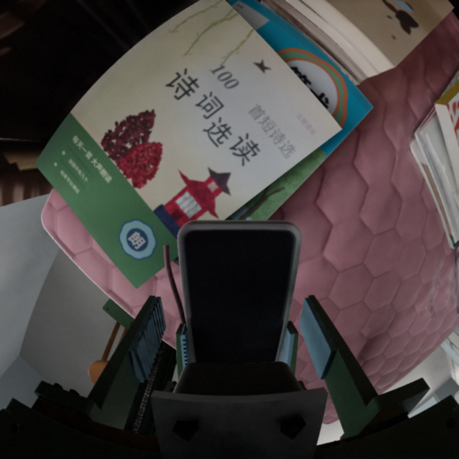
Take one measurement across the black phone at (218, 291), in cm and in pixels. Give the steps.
Physical size ≈ 9.2 cm
Opposite edges: (172, 291), (294, 291)
Size in pixels = 294 - 172 = 122 px
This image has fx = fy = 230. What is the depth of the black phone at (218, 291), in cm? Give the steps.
Depth = focal length * physical size / size in pixels = 230 * 9.2 / 122 = 17.3 cm
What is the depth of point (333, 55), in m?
0.170
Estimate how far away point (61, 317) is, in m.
1.155
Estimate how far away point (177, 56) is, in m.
0.160
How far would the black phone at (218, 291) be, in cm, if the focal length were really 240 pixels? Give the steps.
Depth = focal length * physical size / size in pixels = 240 * 9.2 / 122 = 18.1 cm
